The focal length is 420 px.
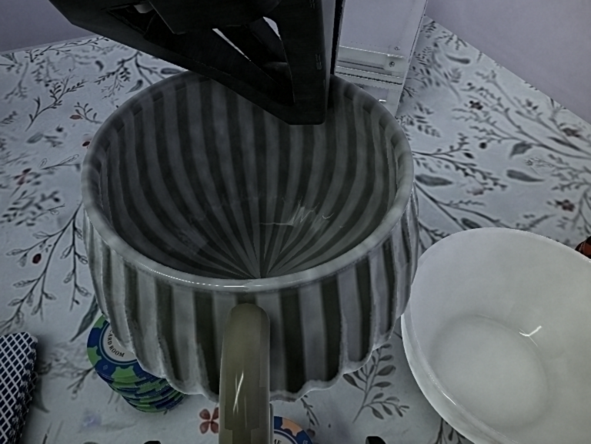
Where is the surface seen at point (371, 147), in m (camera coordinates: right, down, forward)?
(0.026, -0.025, 0.143)

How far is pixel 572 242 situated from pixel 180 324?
0.319m

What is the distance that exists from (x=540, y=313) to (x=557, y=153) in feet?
0.629

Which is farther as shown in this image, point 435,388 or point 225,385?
point 435,388

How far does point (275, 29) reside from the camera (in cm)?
38.8

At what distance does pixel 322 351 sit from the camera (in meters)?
0.102

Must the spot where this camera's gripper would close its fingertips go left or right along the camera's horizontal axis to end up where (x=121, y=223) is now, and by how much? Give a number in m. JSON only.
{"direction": "left", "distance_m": 0.053}

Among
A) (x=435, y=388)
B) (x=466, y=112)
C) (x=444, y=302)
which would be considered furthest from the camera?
(x=466, y=112)

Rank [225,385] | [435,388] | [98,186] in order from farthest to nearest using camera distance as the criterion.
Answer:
[435,388], [98,186], [225,385]

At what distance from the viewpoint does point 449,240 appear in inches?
9.29

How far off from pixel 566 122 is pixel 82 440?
0.470 metres

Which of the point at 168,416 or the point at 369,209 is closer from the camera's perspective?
the point at 369,209

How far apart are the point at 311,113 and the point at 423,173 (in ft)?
0.800

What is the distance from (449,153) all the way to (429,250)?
17.6 centimetres

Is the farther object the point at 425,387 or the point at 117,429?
the point at 117,429

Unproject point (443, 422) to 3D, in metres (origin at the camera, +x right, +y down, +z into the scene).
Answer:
(0.081, 0.110, 0.230)

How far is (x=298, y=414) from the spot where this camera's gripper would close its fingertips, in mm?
147

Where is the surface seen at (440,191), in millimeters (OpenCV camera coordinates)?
(119, -25, 345)

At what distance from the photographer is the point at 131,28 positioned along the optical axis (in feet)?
0.325

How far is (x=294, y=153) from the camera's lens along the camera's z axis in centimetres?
17.3

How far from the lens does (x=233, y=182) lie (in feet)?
0.591

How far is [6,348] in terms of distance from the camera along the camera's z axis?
241mm

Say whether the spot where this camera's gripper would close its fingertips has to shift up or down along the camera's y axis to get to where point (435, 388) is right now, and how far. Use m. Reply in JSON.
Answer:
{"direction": "down", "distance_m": 0.020}

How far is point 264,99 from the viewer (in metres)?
0.135

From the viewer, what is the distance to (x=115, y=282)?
0.099 metres

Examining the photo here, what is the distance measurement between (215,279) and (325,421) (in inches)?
6.98

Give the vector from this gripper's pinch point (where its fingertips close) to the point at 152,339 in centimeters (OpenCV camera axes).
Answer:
(-2.8, -2.4, 0.8)
